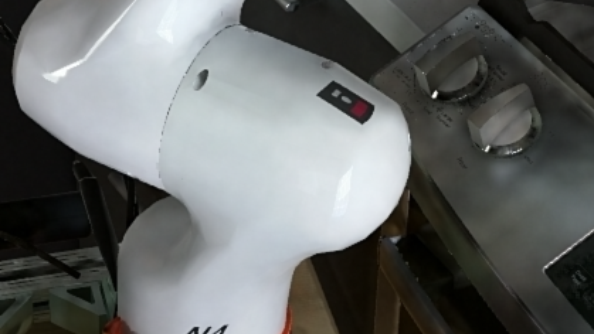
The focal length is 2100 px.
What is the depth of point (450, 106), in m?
1.580
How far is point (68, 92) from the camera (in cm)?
123.3
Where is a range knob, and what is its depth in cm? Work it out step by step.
Pixel: (496, 135)
Edge pixels: (473, 142), (537, 110)
Size in pixels = √((537 − 473)² + (142 − 110)²) = 72 px
Actual size ≈ 5.3 cm
Distance from the camera = focal length × actual size / size in pixels = 2100 × 5.3 / 72 = 154.6 cm
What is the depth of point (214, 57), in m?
1.213
